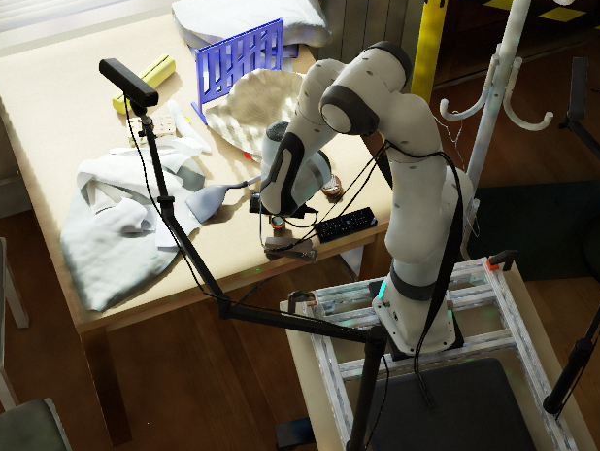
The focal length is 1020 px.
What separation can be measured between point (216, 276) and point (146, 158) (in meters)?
0.403

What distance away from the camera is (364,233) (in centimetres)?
262.5

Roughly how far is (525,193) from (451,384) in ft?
5.010

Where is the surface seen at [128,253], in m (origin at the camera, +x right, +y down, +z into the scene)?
(-0.425, 0.069, 2.516)

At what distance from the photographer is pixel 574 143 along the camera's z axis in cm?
379.2

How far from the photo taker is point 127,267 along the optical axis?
249.1 cm

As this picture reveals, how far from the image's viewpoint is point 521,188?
144.01 inches

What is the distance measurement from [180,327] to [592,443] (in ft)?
4.777

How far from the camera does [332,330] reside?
180.5 cm

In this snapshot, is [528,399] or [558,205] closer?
[528,399]

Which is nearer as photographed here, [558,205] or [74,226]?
[74,226]

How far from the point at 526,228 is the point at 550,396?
4.497 ft

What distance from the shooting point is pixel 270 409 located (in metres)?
3.126

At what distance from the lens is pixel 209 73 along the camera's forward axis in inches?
106.79

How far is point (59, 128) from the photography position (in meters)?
2.773

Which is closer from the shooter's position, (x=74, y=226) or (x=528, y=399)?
(x=528, y=399)

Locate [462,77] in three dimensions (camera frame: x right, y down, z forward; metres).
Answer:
(0.632, -0.576, 3.969)

